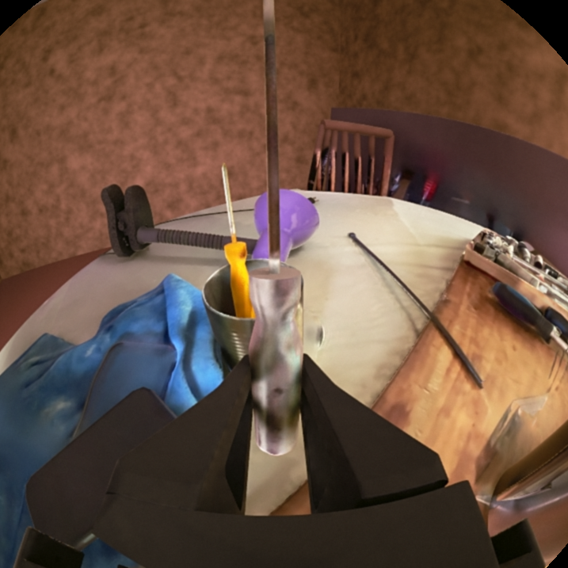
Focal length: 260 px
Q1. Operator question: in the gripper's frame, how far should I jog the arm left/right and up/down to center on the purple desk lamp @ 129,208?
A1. The in-plane displacement from the gripper axis to the purple desk lamp @ 129,208 amounts to 0.225 m to the left and 0.038 m up.

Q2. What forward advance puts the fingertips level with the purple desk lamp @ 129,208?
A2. Roughly 0.296 m ahead of the tips.

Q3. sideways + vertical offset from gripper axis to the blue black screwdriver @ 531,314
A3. It's 0.352 m to the right and 0.047 m down in the gripper's frame.

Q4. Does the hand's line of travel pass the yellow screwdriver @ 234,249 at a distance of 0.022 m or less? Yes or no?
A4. No.

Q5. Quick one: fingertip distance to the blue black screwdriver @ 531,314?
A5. That's about 0.372 m.

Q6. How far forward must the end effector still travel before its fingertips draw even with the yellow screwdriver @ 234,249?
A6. 0.112 m.

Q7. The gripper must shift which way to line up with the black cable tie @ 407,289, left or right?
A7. Easy: right.

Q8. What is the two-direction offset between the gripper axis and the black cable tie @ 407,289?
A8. In the gripper frame, pointing the fingers straight at the black cable tie @ 407,289 calls for a shift of 0.174 m to the right and 0.054 m down.

